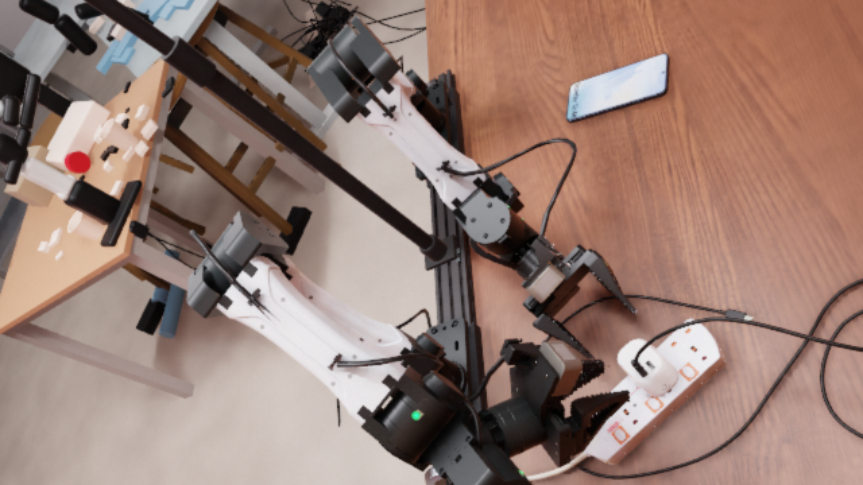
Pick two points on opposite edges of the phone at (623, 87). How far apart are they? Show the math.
Real span ≈ 15.7 cm
Endpoints: (567, 106), (668, 72)
Apparent span = √((668 − 567)² + (106 − 72)²) = 107 px
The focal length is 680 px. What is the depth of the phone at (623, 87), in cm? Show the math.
Distance = focal length × real span / apparent span = 680 × 15.7 / 107 = 99.8 cm
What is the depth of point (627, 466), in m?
0.82
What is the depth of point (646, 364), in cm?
78.8
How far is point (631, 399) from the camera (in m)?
0.82
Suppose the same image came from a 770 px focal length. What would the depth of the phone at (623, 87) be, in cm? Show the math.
Distance = focal length × real span / apparent span = 770 × 15.7 / 107 = 113.0 cm
